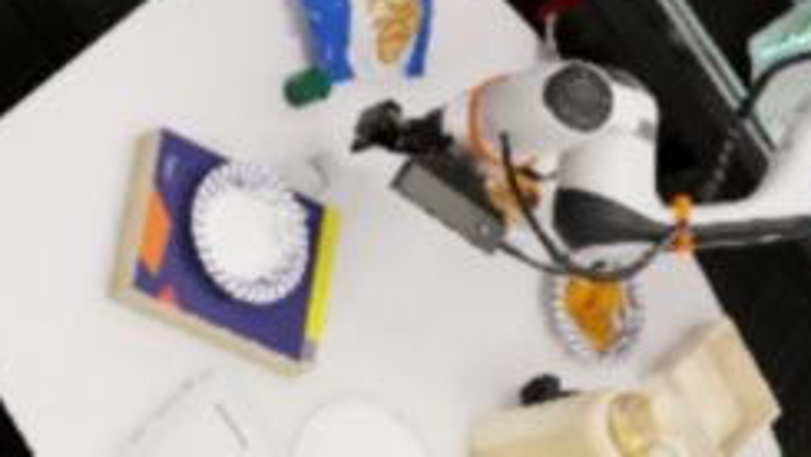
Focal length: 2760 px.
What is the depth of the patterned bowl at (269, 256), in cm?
290.0
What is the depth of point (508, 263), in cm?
315.7
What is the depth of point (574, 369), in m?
3.173
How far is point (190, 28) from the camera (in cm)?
296.5
